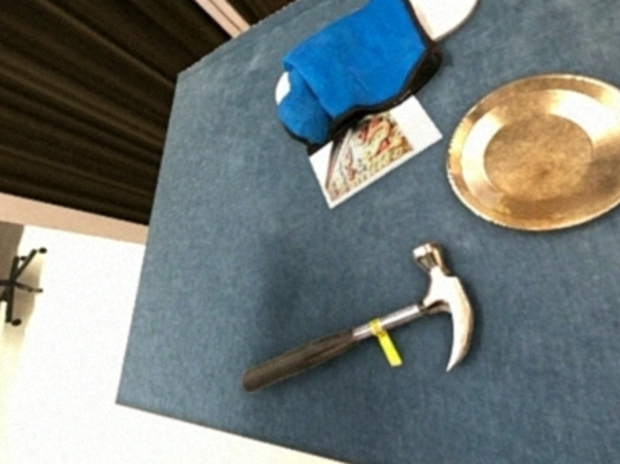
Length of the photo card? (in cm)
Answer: 14.3 cm
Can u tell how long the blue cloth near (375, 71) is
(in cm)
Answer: 20.1 cm
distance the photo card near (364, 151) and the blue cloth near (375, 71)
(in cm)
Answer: 8.7 cm
